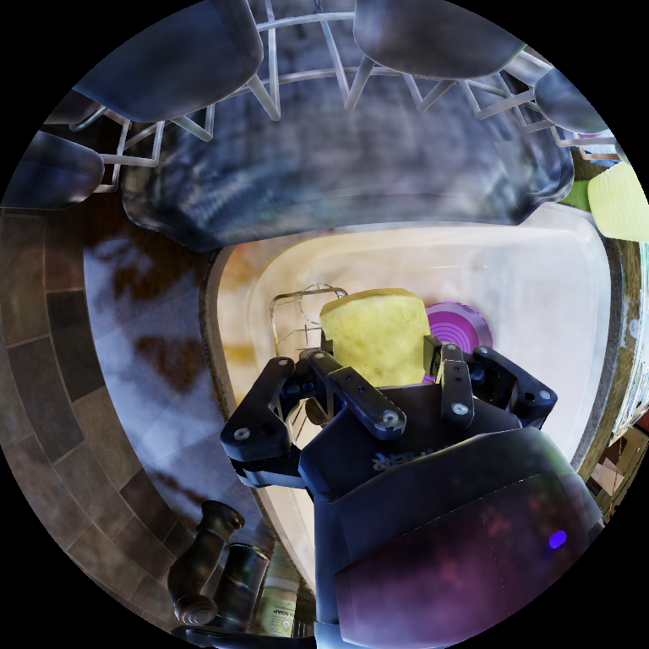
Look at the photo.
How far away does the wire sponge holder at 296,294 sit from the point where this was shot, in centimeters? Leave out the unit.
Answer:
21
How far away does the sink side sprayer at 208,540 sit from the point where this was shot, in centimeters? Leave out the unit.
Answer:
13
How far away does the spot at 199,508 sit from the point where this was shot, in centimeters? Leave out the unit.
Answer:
18
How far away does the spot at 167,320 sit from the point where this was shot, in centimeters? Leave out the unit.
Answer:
14
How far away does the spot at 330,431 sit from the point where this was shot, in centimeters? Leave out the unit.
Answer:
8
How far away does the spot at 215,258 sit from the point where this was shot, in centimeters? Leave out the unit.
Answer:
13
